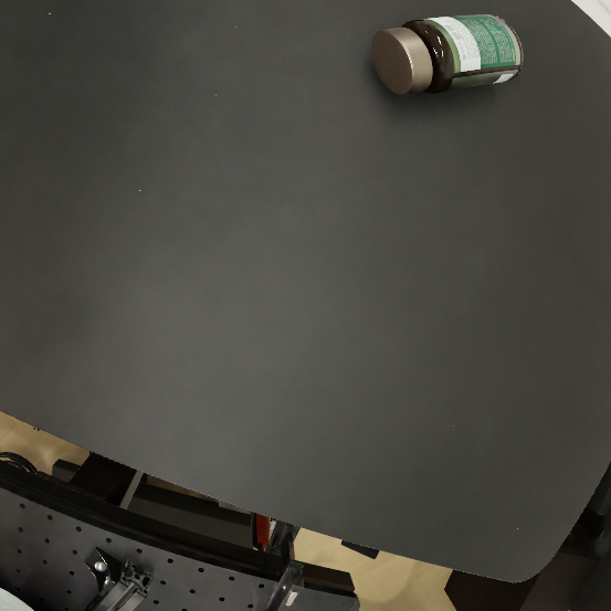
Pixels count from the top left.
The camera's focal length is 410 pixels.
Operator: Between point (534, 183) and the supplement bottle at (459, 43), what's closest to the camera?
Robot: supplement bottle at (459, 43)
Operator: how about point (275, 336), is it farther than 16in from the camera
Write 1 for yes and 0 for no.
Robot: 0
Operator: Would you say point (558, 313) or point (90, 355) is farther from the camera?
Robot: point (558, 313)
Operator: Check: point (309, 582) nearer than 30in to camera? Write 1 for yes and 0 for no.
Robot: 1
Operator: The supplement bottle at (459, 43) and point (558, 313): distance? (Unit: inches)
Robot: 10.0
Operator: Depth estimate for point (401, 122), please. (Unit: inches)
Robot: 12.3
Operator: Give the 3D distance separating point (534, 183) and point (275, 336). (Unit: inches)
Robot: 11.1
Operator: Point (491, 295) is less than 30in from camera, true? Write 1 for yes and 0 for no.
Robot: 1
